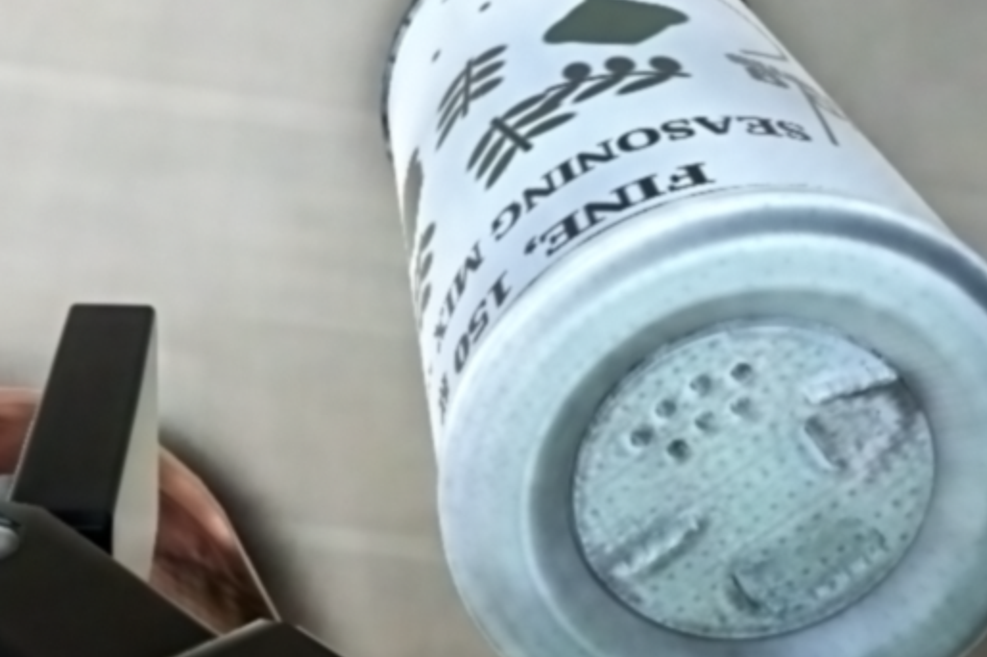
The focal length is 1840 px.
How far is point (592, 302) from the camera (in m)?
0.14
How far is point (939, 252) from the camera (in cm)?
13.8
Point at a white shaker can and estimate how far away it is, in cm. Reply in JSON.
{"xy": [776, 369], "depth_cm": 14.3}
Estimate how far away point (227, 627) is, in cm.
26.8
